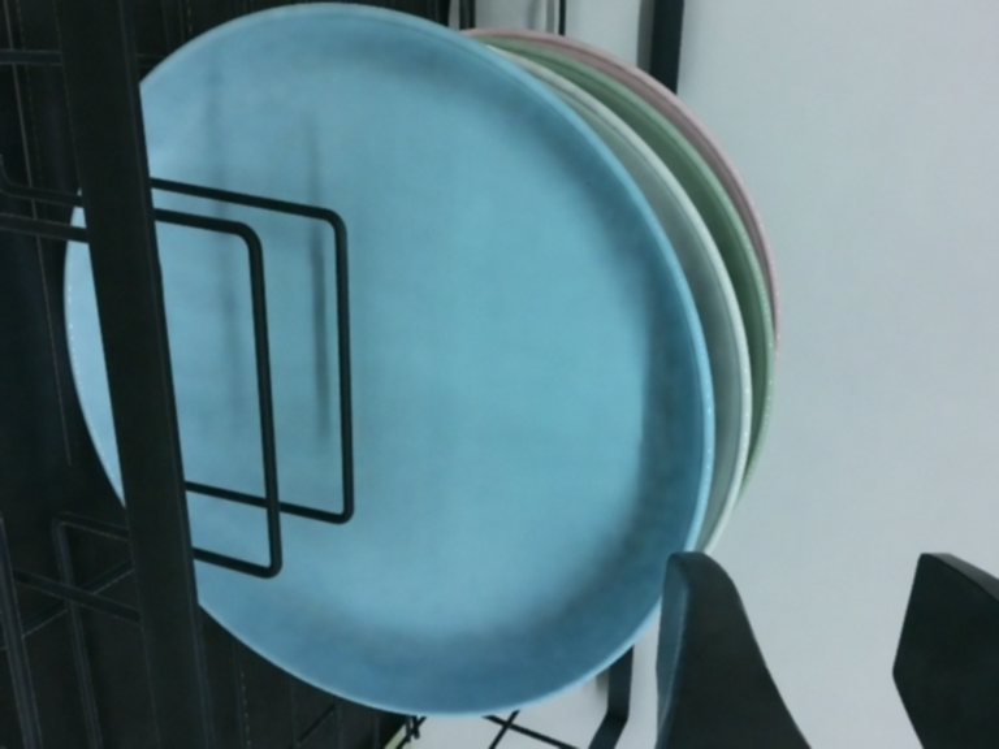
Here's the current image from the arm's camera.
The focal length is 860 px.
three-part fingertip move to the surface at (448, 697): left 0.055 metres, down 0.092 metres, forward 0.089 metres
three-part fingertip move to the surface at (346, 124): left 0.077 metres, up 0.058 metres, forward 0.118 metres
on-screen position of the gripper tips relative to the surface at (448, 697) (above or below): above
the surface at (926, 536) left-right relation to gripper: right
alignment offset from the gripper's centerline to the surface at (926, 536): right 0.150 metres, down 0.124 metres
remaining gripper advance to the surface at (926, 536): 0.224 metres
